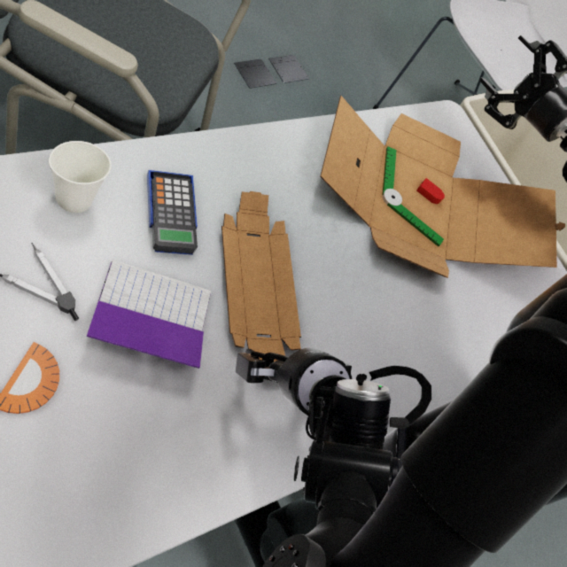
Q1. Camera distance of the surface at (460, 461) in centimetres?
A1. 44.1 cm

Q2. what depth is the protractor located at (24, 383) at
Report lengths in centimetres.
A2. 83.8 cm

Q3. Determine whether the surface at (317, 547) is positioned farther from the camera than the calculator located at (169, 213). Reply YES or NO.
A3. NO

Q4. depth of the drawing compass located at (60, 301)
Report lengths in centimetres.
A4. 89.8 cm

